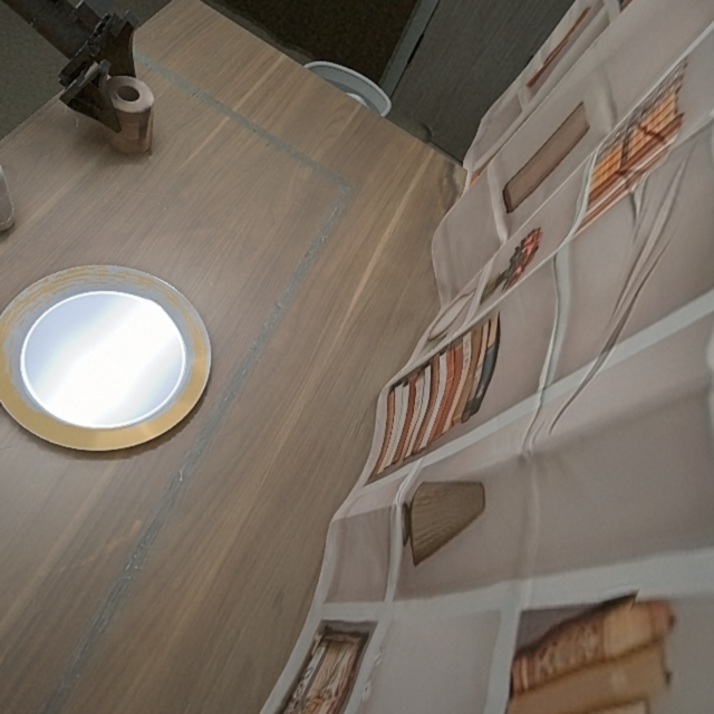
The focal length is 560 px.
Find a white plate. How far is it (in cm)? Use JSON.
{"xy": [95, 321], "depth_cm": 74.8}
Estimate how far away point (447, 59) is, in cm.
226.6
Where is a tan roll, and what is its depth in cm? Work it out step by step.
Position in the image: (138, 138)
Opposite edges: (126, 152), (130, 77)
Apparent size = √((130 − 126)² + (152 − 77)²) = 75 px
Real size ≈ 10.7 cm
Depth = focal length × real size / apparent size = 560 × 10.7 / 75 = 79.9 cm
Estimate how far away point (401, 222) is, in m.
1.022
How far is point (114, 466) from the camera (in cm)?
68.5
